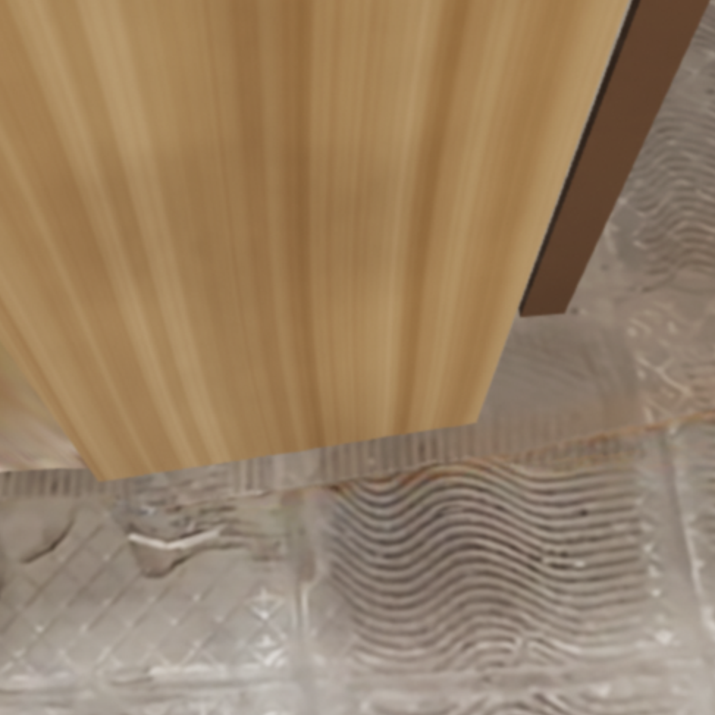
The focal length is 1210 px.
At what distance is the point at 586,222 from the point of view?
41.72 inches

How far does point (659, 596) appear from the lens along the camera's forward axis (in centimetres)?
116.2

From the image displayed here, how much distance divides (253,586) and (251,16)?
0.75 m

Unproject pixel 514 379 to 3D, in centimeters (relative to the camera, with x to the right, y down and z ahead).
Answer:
(15.5, 2.1, 123.2)

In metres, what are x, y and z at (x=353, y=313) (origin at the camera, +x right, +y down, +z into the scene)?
(-0.004, -0.030, 0.831)

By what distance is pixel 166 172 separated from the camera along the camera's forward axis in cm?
60.6

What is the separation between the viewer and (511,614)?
1.15 meters

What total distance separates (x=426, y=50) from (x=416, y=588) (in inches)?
27.69

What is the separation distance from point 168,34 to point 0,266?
0.22 meters

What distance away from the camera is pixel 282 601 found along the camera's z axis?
115.1 cm

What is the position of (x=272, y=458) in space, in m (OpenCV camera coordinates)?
(-0.085, 0.099, 1.198)

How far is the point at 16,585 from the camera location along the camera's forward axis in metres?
1.15

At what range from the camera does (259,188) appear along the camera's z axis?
640 millimetres

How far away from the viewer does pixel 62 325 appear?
0.76 meters

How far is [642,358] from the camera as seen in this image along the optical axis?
1.24 metres

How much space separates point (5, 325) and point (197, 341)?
0.14 metres
